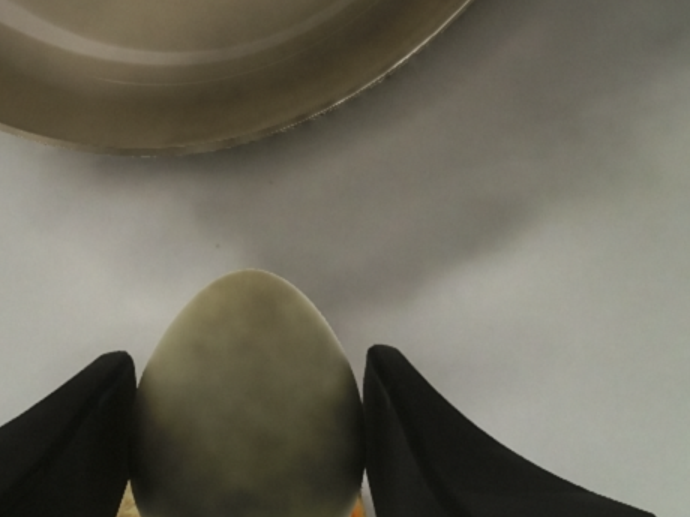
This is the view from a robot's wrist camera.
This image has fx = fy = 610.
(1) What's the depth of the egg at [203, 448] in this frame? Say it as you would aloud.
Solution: Ninety-seven millimetres.
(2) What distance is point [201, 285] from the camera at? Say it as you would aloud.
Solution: One hundred ninety-six millimetres.
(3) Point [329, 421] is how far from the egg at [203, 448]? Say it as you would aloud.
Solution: Twenty-two millimetres.
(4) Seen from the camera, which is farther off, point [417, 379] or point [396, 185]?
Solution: Point [396, 185].
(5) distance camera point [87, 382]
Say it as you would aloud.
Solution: One hundred three millimetres.
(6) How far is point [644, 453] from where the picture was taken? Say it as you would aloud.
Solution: Two hundred twelve millimetres.
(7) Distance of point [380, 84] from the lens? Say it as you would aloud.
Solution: One hundred sixty-seven millimetres.
